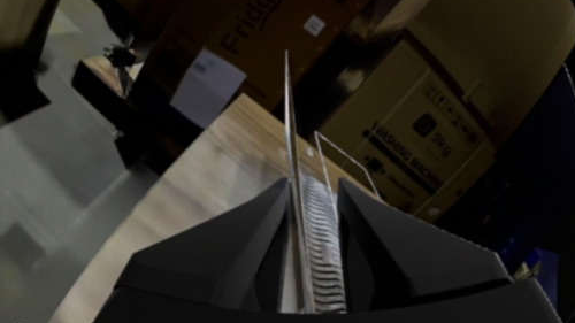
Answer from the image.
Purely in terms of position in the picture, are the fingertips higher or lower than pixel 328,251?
Higher
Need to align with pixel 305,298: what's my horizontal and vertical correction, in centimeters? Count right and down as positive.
-0.6, 13.3
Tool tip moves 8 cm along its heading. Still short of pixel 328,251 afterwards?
Nope
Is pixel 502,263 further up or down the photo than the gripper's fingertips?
Down
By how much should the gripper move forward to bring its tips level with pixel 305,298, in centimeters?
3.1
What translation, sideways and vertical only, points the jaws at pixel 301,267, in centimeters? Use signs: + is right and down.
-1.0, 13.5
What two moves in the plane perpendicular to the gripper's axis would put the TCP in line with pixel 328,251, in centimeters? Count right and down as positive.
1.1, 9.1
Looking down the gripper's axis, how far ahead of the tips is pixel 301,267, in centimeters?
6.5
